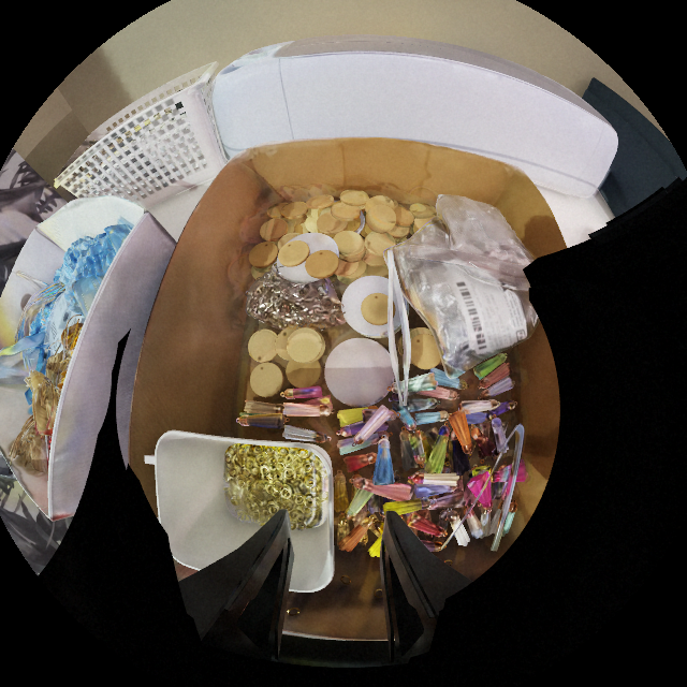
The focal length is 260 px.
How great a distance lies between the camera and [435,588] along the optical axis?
0.132ft

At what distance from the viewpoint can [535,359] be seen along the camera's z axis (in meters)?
0.169

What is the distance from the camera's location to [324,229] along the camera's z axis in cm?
20.9

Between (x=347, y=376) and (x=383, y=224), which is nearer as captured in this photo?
(x=347, y=376)

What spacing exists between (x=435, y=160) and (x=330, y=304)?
16.0cm

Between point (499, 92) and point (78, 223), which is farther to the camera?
point (78, 223)

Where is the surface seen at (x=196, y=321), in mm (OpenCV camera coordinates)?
(-103, -15, 166)

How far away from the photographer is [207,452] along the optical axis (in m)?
0.150

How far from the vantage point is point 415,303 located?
0.189 m

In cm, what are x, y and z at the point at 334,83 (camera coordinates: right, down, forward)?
(-0.9, -24.8, 16.5)

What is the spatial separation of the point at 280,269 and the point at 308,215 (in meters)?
0.068

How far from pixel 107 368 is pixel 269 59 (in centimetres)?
30.3

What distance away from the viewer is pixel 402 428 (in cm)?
17.5

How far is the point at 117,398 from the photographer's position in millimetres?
127

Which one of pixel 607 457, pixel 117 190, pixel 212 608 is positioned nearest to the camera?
pixel 607 457

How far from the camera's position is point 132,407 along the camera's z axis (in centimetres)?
11.7

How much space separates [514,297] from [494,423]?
9.4cm
